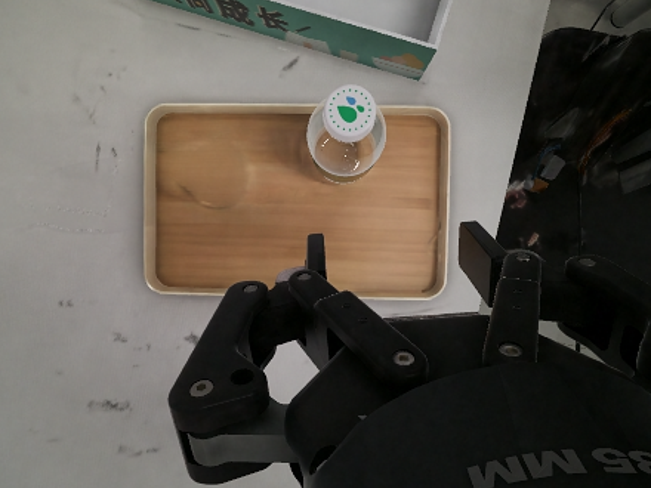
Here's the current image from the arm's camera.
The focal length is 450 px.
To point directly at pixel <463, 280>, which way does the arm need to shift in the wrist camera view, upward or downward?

For pointing at pixel <463, 280>, the required shift in the wrist image is down.

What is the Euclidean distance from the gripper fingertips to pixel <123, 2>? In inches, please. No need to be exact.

From the end effector fingertips to pixel <123, 2> it is 17 inches.

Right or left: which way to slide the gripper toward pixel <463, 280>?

Measured against the claw, pixel <463, 280> lies right.

